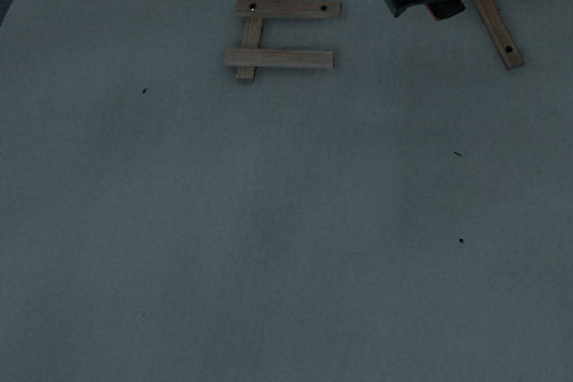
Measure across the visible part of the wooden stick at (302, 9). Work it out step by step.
Real size: about 10.9 cm
Opposite edges: (235, 8), (340, 10)
Apparent size = sqrt((340 - 235)^2 + (10 - 8)^2) = 105 px
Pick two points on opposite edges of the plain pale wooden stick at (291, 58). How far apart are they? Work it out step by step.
Real size: about 11.0 cm
Opposite edges: (224, 56), (334, 60)
Apparent size = sqrt((334 - 224)^2 + (60 - 56)^2) = 110 px
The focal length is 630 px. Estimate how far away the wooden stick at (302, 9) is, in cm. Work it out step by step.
Depth = focal length * real size / apparent size = 630 * 10.9 / 105 = 65.4 cm
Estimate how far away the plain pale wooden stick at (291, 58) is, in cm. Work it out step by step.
Depth = focal length * real size / apparent size = 630 * 11.0 / 110 = 63.0 cm
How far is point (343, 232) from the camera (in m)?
0.544
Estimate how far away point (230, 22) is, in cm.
66.9
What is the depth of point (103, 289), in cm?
54.2
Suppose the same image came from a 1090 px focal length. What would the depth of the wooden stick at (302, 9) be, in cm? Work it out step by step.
Depth = focal length * real size / apparent size = 1090 * 10.9 / 105 = 113.2 cm
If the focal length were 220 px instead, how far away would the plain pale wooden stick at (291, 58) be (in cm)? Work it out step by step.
Depth = focal length * real size / apparent size = 220 * 11.0 / 110 = 22.0 cm
